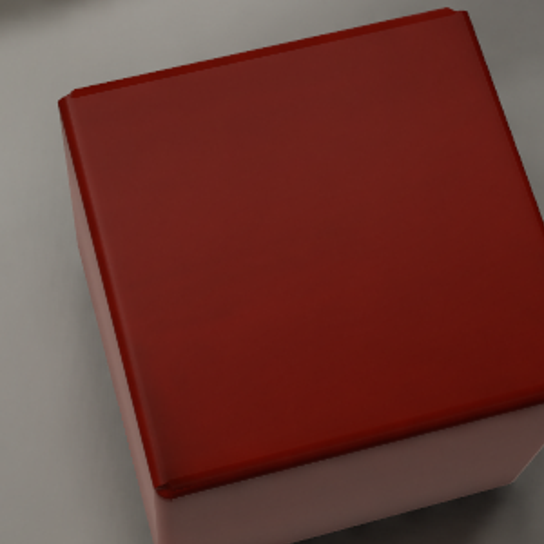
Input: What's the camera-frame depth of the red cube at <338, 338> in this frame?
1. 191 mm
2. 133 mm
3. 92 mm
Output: 1
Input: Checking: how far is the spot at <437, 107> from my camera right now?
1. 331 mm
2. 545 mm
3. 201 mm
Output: 3
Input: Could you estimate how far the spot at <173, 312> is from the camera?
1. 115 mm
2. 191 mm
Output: 2
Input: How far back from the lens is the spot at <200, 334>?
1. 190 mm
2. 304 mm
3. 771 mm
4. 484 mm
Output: 1
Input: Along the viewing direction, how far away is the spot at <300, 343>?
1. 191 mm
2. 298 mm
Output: 1
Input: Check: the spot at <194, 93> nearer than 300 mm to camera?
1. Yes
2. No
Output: 1
